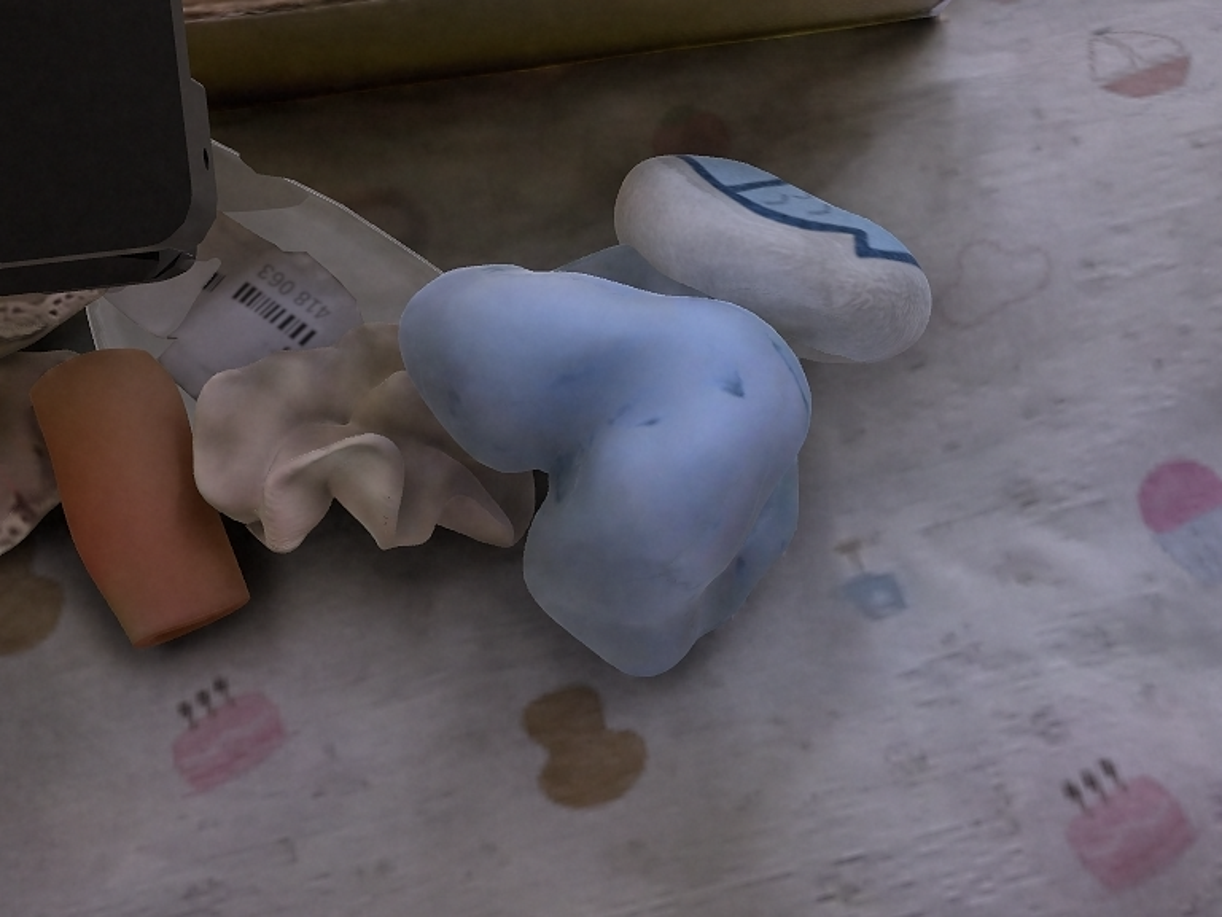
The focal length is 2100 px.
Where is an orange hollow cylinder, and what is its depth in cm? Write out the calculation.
Pixel: (136, 452)
Opposite edges: (87, 351), (184, 635)
Apparent size = √((184 - 87)² + (635 - 351)²) = 300 px
Real size ≈ 5.8 cm
Depth = focal length × real size / apparent size = 2100 × 5.8 / 300 = 40.6 cm
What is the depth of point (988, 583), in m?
0.39
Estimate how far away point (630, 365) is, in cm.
35.0
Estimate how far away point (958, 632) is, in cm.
38.3
